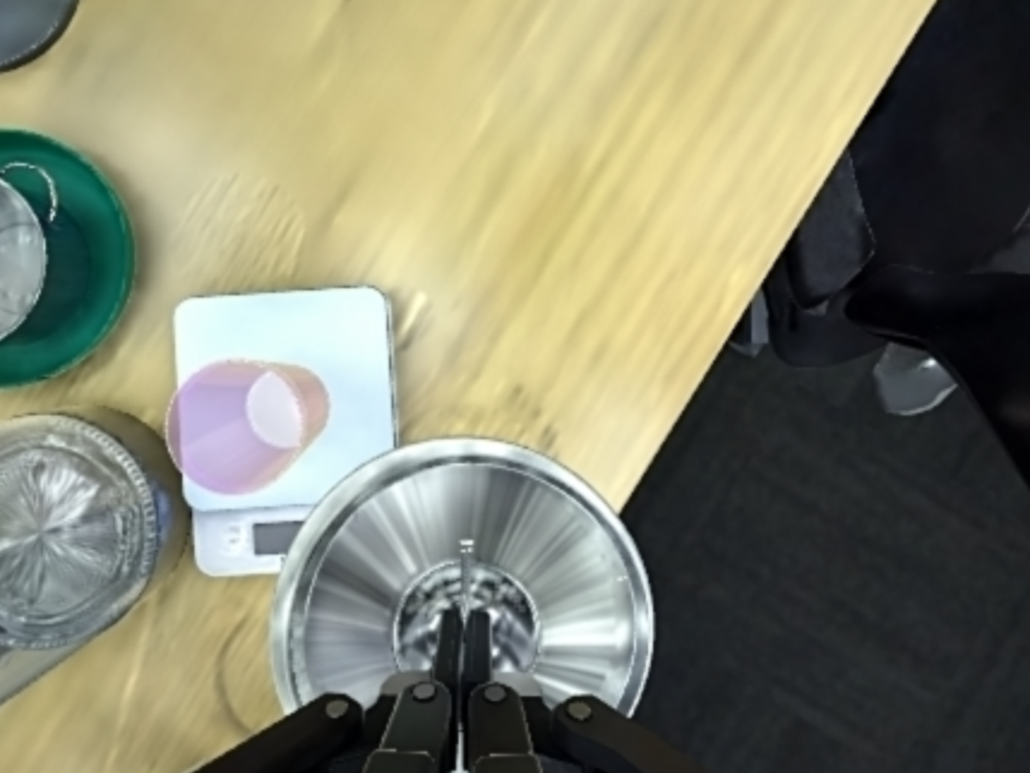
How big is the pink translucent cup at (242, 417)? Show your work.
Actual size ≈ 8.3 cm
Endpoints: (194, 370), (290, 465)
Size in the image = sqrt((290 - 194)^2 + (465 - 370)^2) = 135 px
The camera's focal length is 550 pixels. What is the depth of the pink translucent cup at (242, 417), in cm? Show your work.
Distance = focal length * actual size / size in the image = 550 * 8.3 / 135 = 33.8 cm
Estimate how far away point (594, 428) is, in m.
0.405
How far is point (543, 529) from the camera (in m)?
0.176
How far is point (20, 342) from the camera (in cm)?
37.8
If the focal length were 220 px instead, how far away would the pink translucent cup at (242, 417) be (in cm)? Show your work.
Distance = focal length * actual size / size in the image = 220 * 8.3 / 135 = 13.5 cm
